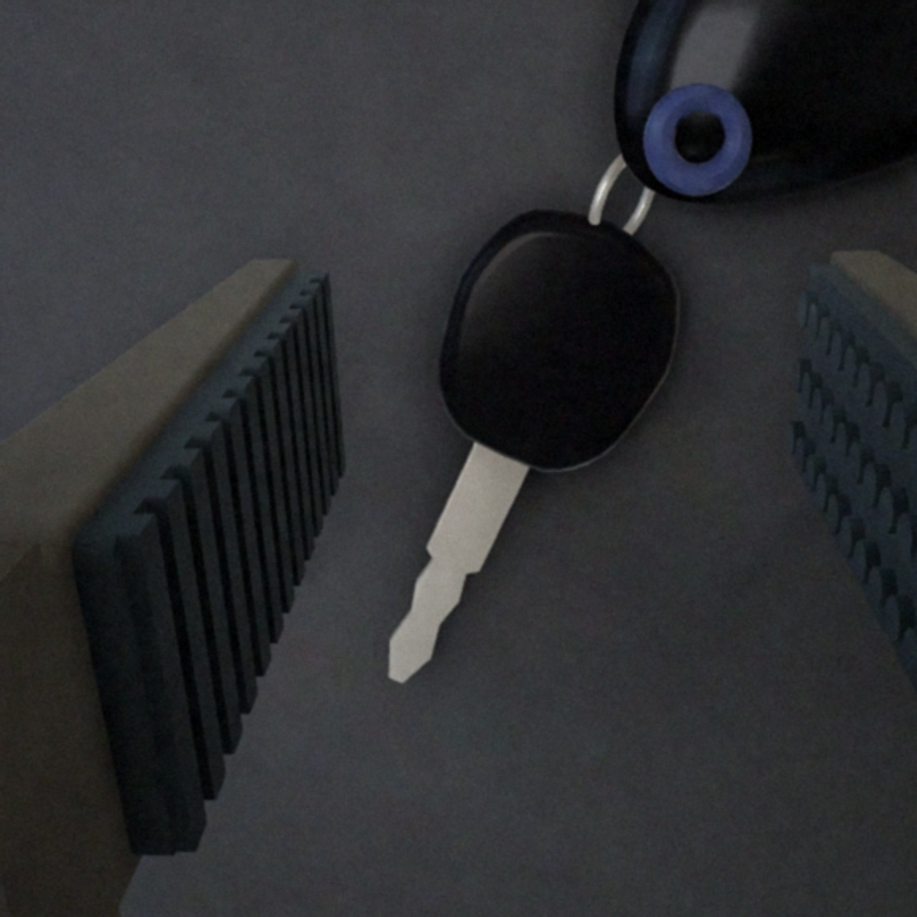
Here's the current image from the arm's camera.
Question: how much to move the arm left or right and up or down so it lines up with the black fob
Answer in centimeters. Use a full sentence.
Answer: Lining up the fingers on the black fob means moving them 3.3cm to the right and 2.3cm up.

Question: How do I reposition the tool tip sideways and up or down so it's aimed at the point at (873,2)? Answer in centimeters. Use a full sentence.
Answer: To point right at the point at (873,2), I need to shift 3.3cm to the right and 3.0cm up.

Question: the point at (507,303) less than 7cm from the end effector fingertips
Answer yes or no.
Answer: Yes.

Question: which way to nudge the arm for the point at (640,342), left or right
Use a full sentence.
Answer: Relative to the gripper, the point at (640,342) is on the right.

